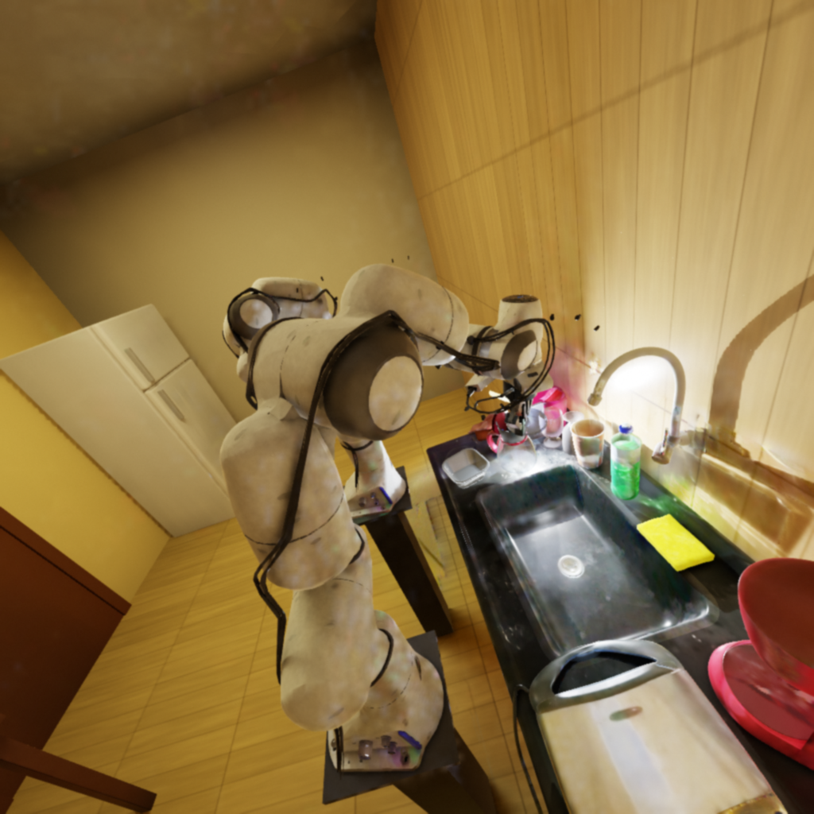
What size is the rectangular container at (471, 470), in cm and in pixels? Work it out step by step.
Actual size ≈ 12.0 cm
Opposite edges: (454, 454), (479, 480)
Size in pixels = √((479 − 454)² + (480 − 454)²) = 36 px
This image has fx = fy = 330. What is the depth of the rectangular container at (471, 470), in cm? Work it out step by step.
Distance from the camera = focal length × actual size / size in pixels = 330 × 12.0 / 36 = 110.0 cm
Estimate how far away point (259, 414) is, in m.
0.316
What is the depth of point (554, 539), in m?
0.915
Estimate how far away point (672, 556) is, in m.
0.674
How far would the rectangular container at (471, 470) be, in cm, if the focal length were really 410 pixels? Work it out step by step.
Distance from the camera = focal length × actual size / size in pixels = 410 × 12.0 / 36 = 136.7 cm
